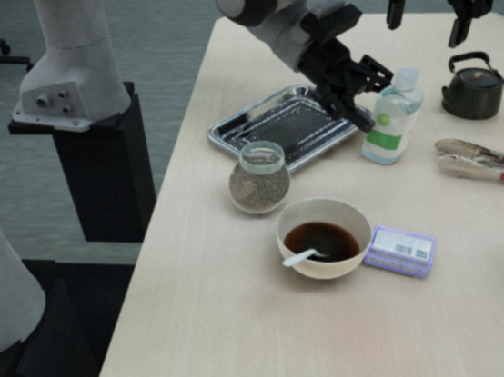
- the glass jar located at (x=270, y=180) grip opening: 8.7 cm
- sensor-to-clear bottle located at (x=402, y=108) distance: 72.1 cm
